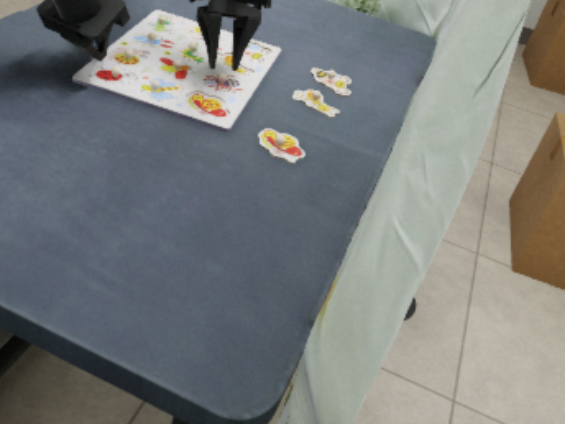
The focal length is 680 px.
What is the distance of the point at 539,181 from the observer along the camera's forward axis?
2094 mm

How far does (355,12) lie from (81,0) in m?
0.682

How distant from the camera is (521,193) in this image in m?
2.254

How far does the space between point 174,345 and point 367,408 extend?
1.051 meters

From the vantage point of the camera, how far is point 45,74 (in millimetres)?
860

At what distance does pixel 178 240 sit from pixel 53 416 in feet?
2.684

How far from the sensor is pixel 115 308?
0.582m

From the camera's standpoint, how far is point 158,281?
2.033 feet

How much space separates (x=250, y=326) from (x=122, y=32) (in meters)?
0.597

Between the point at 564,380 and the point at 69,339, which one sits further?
the point at 564,380

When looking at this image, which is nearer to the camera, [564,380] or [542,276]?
[564,380]

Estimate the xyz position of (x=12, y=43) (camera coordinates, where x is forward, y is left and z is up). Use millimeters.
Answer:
(905, 377, 234)

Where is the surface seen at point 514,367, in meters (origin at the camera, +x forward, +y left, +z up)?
(1.753, -0.565, -0.377)

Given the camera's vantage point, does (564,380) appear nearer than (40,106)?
No

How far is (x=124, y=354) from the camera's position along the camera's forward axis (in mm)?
547

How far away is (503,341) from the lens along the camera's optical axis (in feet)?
5.964

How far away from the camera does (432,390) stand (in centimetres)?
162.4

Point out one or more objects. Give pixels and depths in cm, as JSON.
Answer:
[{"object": "insect knob puzzle board", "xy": [252, 71], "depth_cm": 100.1}]
